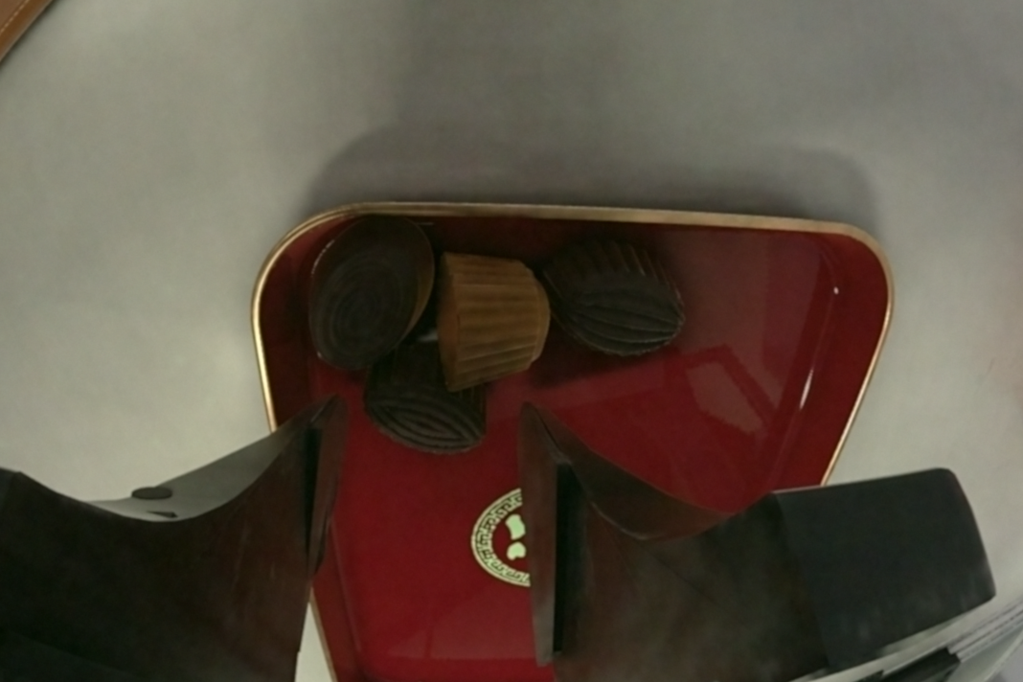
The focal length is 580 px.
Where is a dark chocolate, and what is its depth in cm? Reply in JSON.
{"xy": [623, 309], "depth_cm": 12.7}
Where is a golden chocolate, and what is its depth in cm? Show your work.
Position in the image: (498, 339)
Endpoints: (490, 380), (494, 257)
Span in pixels = sqrt((494 - 490)**2 + (380 - 257)**2) = 123 px
Physical span ~ 2.8 cm
Depth = focal length * physical span / span in pixels = 580 * 2.8 / 123 = 13.2 cm
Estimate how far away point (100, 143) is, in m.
0.133
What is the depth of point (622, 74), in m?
0.124
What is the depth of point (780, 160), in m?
0.130
